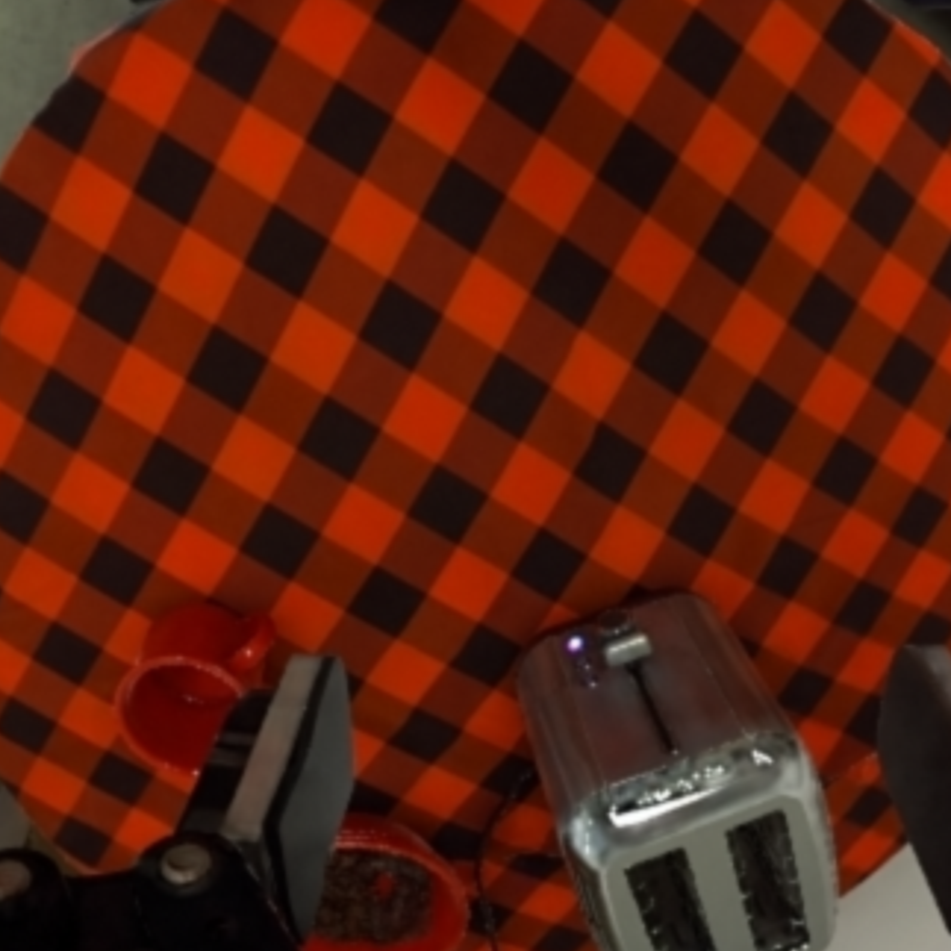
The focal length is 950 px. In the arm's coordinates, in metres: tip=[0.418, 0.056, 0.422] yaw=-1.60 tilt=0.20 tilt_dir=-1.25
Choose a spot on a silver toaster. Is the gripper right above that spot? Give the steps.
Silver toaster: at (702, 875)
Spot straight below the gripper: (434, 260)
Gap right in the image ≈ 0.122 m
Gap up in the image ≈ -0.320 m
Image right, in the arm's axes = (cos(yaw), sin(yaw)) = (cos(-1.60), sin(-1.60)) = (-0.029, -1.000)
Image up, in the arm's axes = (-sin(yaw), cos(yaw)) = (1.000, -0.029)
Move = gap right × image right + gap up × image up = 0.122 × (-0.029, -1.000) + (-0.320) × (1.000, -0.029) = (-0.324, -0.113) m
New position = tip + move = (0.418, 0.056) + (-0.324, -0.113) = (0.094, -0.057) m
Distance to move = √((-0.324)² + (-0.113)²) = 0.343 m
Lined up (within 0.02 m)? 0.343 ≥ 0.02, so no
